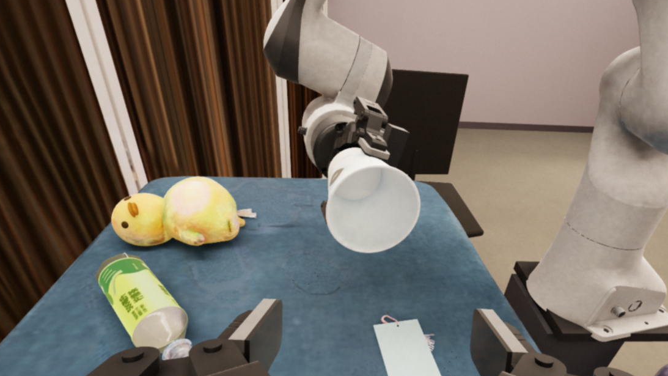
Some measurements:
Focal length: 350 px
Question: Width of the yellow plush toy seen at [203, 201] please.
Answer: The yellow plush toy seen at [203, 201] has a width of 110 millimetres.

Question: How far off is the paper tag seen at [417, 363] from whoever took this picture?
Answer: The distance from the camera to the paper tag seen at [417, 363] is 462 millimetres.

